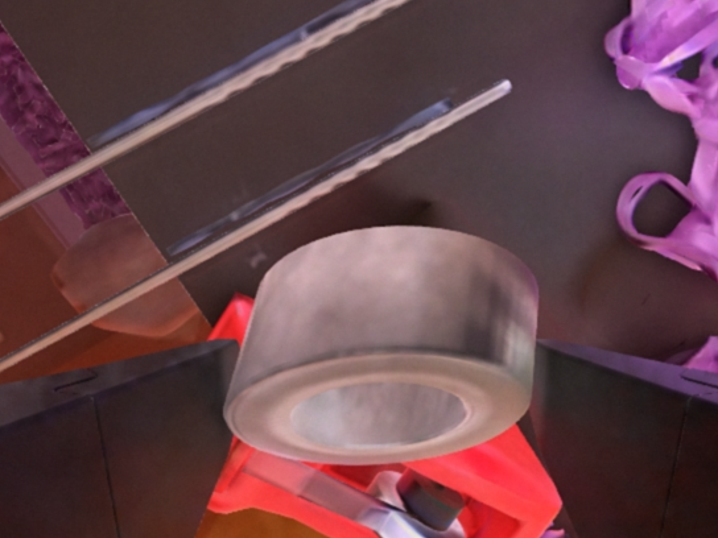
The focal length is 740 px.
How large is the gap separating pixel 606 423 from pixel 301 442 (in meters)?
0.053

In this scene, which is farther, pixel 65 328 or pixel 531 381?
pixel 65 328

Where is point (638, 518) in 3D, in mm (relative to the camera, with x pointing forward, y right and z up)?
(84, 32, -29)

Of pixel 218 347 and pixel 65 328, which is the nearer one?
pixel 218 347

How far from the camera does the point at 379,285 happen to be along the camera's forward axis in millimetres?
101

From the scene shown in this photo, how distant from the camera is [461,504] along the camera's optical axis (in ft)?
0.925

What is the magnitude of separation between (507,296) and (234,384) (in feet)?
0.137

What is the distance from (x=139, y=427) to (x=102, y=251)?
79.3 centimetres

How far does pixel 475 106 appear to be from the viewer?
0.951 feet

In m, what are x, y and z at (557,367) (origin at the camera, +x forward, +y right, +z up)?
(0.107, 0.029, -0.014)

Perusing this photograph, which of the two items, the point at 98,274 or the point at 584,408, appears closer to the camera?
the point at 584,408

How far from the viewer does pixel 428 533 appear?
0.885 ft

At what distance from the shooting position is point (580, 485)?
0.330 feet

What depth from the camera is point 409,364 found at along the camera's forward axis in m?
0.099

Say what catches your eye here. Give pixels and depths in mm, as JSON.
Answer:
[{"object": "long thin beige rod", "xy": [192, 257], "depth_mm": 278}, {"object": "tape roll", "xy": [391, 360], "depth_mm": 98}]

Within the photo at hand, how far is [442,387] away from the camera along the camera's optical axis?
10.6cm

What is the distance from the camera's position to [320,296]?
10.3 centimetres

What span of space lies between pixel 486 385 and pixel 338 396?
0.109 feet
